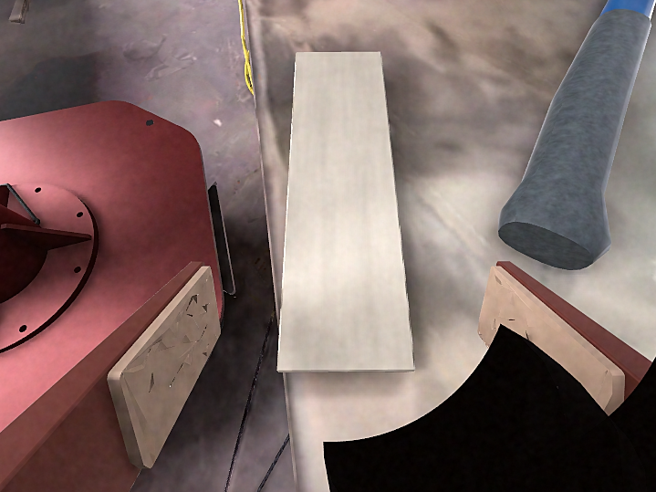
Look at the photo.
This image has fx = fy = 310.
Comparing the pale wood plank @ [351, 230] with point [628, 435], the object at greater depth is the pale wood plank @ [351, 230].
